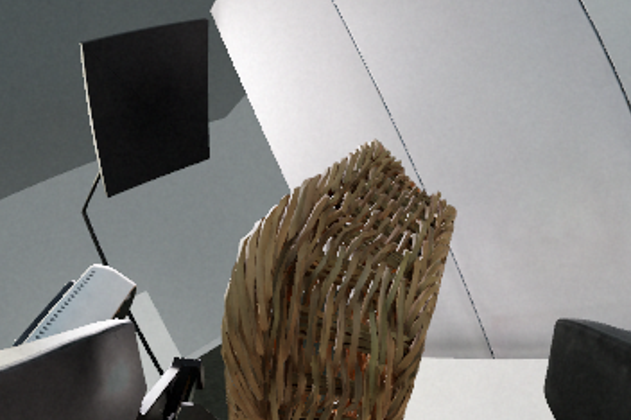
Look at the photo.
Input: Do I correct left or right to get aligned with the brown wicker basket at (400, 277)?
Output: right
Input: How far in front of the end effector tip, along its axis, is the brown wicker basket?
Output: 6.0 cm
Input: left or right of the jaws: the surface at (300, 266)
Output: left
Input: Along the gripper's pointing direction, would the surface at (300, 266) lie beyond a 7 cm advance?
Output: no
